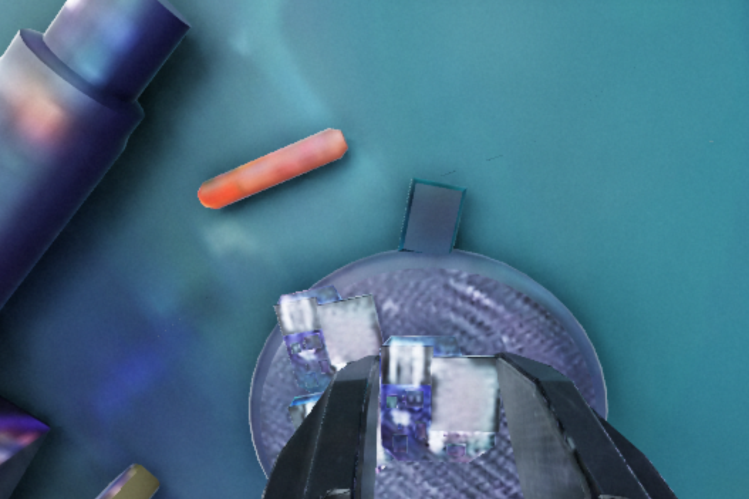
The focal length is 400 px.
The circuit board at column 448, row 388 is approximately 31 millimetres in width.
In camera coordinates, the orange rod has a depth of 118 millimetres.
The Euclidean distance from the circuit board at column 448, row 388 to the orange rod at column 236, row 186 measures 84 millimetres.
